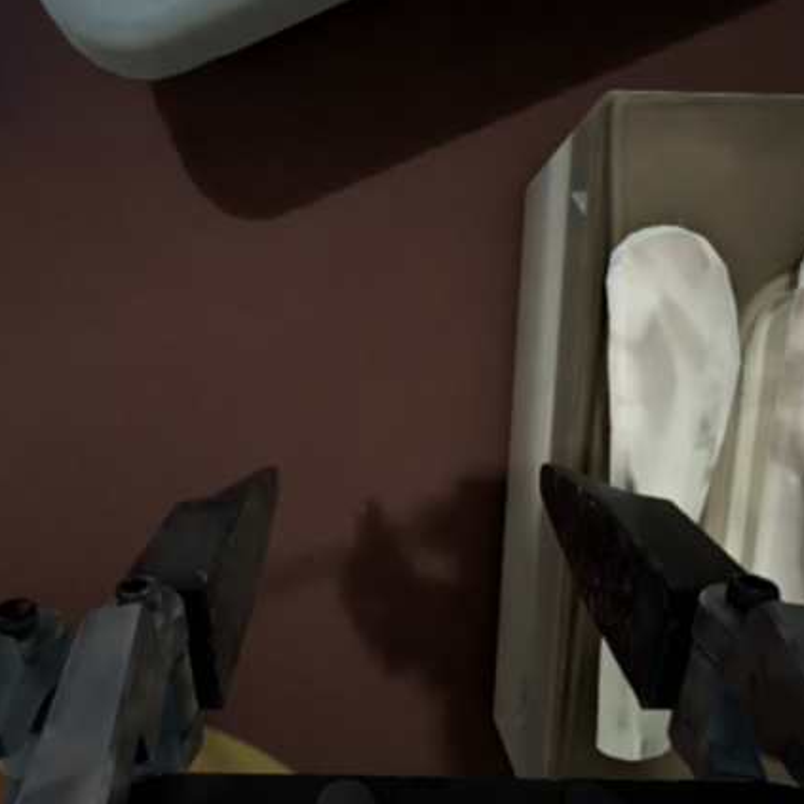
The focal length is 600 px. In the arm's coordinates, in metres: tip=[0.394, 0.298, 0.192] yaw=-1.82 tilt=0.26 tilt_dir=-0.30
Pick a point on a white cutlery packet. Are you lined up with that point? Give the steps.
White cutlery packet: at (668, 434)
Spot straight below the gripper: (388, 432)
Offset right in the image ≈ 0.068 m
Offset up in the image ≈ 0.007 m
Image right, in the arm's axes = (cos(yaw), sin(yaw)) = (cos(-1.82), sin(-1.82)) = (-0.247, -0.969)
Image up, in the arm's axes = (-sin(yaw), cos(yaw)) = (0.969, -0.247)
Move = offset right × image right + offset up × image up = 0.068 × (-0.247, -0.969) + 0.007 × (0.969, -0.247) = (-0.010, -0.068) m
Goal = tip + move = (0.394, 0.298) + (-0.010, -0.068) = (0.384, 0.230) m
Distance to move = √((-0.010)² + (-0.068)²) = 0.069 m
Lined up (within 0.02 m)? 0.069 ≥ 0.02, so no
